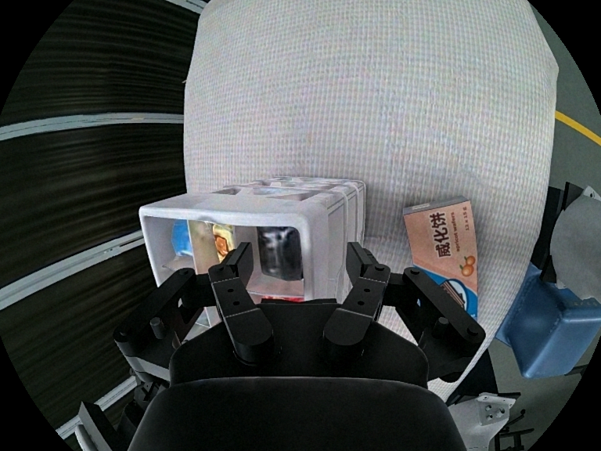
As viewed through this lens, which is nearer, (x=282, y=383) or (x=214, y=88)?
(x=282, y=383)

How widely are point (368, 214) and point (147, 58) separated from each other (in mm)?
920

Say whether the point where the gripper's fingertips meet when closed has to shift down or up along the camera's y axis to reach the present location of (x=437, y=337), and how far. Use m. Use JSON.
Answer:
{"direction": "down", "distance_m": 0.022}

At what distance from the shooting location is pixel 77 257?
47.7cm

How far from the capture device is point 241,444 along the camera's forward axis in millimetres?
15

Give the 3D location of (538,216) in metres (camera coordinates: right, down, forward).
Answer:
(0.370, -0.014, 0.197)

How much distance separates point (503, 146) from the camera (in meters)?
0.205

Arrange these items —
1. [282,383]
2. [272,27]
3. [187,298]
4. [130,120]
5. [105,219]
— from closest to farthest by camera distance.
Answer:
[282,383] → [187,298] → [272,27] → [105,219] → [130,120]

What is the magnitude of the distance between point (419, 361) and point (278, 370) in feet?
0.136

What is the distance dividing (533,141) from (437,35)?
21.2 cm

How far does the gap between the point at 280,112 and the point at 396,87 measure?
190 millimetres

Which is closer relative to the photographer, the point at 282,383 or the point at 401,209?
the point at 282,383

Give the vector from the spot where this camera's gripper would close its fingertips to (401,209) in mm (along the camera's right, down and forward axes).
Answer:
(148, -44, 148)

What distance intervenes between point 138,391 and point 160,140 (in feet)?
3.272

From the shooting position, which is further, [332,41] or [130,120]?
[130,120]

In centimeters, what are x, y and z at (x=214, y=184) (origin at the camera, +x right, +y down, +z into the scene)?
(-18.5, -8.8, 44.1)

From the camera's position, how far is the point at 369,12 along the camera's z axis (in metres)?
0.220

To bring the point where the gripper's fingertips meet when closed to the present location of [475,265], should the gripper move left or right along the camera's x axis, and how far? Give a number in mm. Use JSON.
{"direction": "right", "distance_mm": 238}

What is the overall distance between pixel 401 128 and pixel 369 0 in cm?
23.7

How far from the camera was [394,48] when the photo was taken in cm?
23.1

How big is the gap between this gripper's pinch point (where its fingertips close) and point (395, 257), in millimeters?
229

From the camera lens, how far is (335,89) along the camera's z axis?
289 mm

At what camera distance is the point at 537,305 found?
267mm

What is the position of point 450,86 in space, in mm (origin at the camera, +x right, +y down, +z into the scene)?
(211, -196, 216)

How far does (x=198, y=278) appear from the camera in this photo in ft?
0.348

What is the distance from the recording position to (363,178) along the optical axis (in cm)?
31.2

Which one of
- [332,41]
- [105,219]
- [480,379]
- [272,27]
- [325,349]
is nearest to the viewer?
[325,349]
